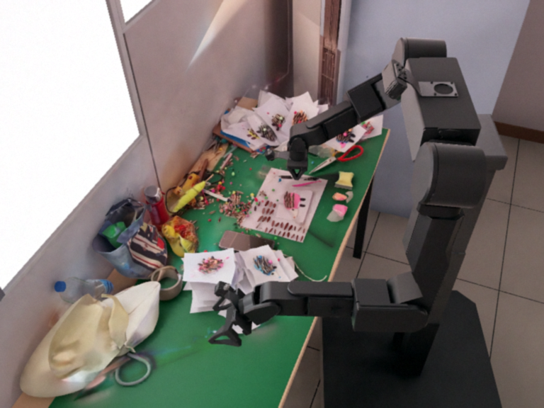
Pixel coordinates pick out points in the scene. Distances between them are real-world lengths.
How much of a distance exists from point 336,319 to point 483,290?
2.681ft

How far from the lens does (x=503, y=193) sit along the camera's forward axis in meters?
2.897

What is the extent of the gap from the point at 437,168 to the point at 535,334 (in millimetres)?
1677

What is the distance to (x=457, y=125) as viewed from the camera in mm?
1062

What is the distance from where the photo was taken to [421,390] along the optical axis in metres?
1.889

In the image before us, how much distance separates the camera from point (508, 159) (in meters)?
3.082

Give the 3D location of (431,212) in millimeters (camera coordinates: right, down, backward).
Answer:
(311, 16, -1058)

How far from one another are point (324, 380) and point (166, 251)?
74.9cm

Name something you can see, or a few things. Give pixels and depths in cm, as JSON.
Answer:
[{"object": "blue hedgehog card", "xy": [263, 260], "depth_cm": 158.7}, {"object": "red scissors", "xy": [322, 166], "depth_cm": 194.7}, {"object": "large white paper sheet", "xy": [319, 190], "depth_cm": 187.8}, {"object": "beige cloth bag", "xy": [76, 355], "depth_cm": 140.1}, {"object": "striped tote bag", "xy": [137, 253], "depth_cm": 157.9}]

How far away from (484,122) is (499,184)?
185.3 cm

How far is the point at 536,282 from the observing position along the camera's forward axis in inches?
98.37

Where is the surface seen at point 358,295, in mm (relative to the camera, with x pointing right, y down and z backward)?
(198, 207, -1231)

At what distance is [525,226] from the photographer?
2735mm

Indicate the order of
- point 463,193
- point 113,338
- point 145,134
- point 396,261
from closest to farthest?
point 463,193 < point 113,338 < point 145,134 < point 396,261

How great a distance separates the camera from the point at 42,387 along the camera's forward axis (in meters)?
1.344

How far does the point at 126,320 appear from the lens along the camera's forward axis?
1.425 metres

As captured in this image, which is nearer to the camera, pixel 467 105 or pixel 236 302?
pixel 467 105

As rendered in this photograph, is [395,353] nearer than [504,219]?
Yes
